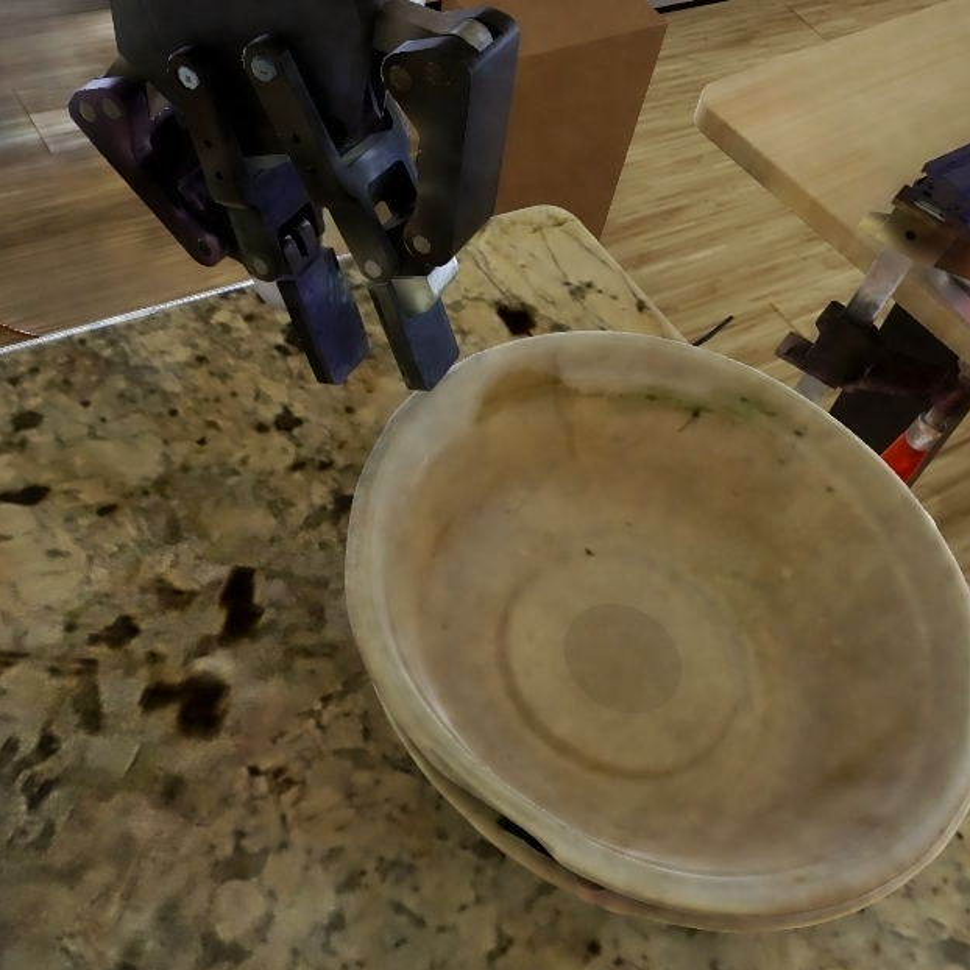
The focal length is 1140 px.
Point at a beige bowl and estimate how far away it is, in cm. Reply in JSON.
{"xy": [682, 518], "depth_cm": 43.4}
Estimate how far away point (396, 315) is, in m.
0.32
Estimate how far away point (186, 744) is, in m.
0.37
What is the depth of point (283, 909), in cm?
34.2
